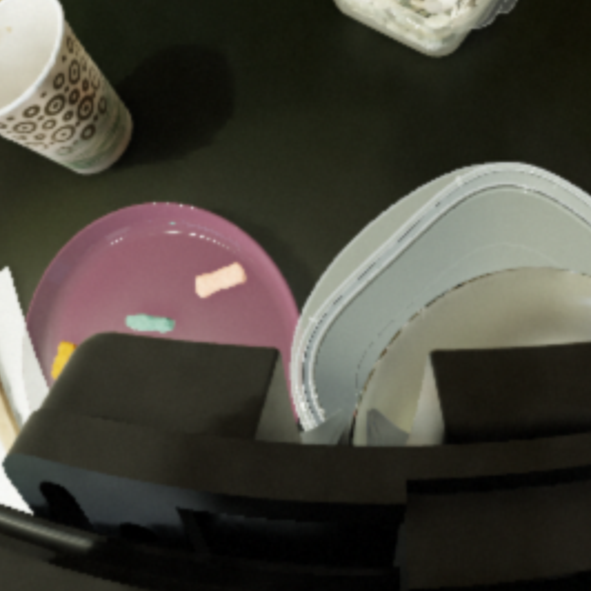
The camera is separated from the white patterned paper cup at (23, 76) by 0.323 meters.
Relative to the camera, the spot at pixel (294, 163) sits at a depth of 0.335 meters.
From the white patterned paper cup at (23, 76) to the spot at pixel (269, 27) it is 0.180 meters.
